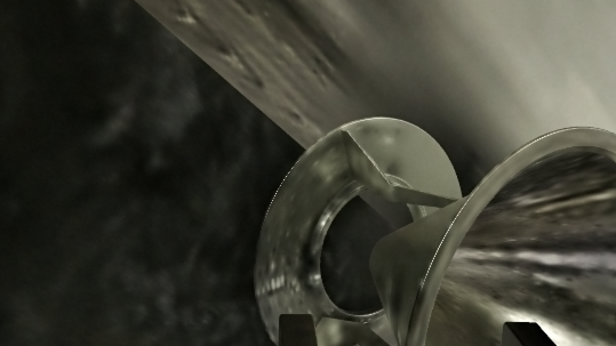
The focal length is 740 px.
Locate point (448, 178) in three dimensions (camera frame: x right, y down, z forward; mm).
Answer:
(55, 2, 293)

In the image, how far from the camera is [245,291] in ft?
0.816

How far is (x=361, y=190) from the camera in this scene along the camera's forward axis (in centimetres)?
26.4

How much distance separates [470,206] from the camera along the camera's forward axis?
7.17 inches

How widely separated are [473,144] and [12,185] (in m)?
1.444

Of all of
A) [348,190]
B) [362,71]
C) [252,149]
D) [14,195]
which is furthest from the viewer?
[362,71]

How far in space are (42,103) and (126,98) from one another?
0.079ft

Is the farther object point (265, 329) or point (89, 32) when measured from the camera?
point (265, 329)

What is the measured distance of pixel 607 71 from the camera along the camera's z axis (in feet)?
5.893

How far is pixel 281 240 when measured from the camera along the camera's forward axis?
25.1 centimetres

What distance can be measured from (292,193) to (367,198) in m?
1.188

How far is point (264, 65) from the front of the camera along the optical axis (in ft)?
4.080

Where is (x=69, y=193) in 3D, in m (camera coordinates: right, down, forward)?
(-0.068, 0.006, 0.207)

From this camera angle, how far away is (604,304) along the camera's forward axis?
0.247 metres

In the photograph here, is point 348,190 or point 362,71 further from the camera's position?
point 362,71

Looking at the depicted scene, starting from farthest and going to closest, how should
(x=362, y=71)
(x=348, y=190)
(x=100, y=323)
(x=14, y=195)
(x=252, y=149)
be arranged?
(x=362, y=71) → (x=348, y=190) → (x=252, y=149) → (x=100, y=323) → (x=14, y=195)

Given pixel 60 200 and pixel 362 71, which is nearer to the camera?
pixel 60 200

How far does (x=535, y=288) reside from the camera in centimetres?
25.5

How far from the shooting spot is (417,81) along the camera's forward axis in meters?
1.452

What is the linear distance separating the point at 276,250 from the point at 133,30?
88mm

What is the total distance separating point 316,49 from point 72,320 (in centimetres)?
111.8

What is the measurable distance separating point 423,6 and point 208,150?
1.258m

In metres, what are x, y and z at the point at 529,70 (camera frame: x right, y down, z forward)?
(0.476, -0.221, 1.635)
